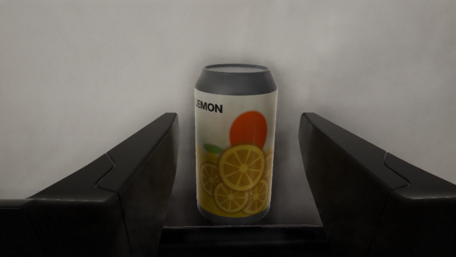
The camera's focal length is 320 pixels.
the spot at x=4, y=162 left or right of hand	left
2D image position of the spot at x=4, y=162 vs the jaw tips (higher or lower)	lower
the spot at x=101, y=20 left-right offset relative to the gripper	0.049 metres to the left
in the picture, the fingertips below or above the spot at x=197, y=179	above
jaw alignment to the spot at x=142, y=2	0.034 metres to the left, then 0.037 metres up
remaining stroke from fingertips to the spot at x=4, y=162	0.011 metres
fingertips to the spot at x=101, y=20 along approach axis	0.023 metres
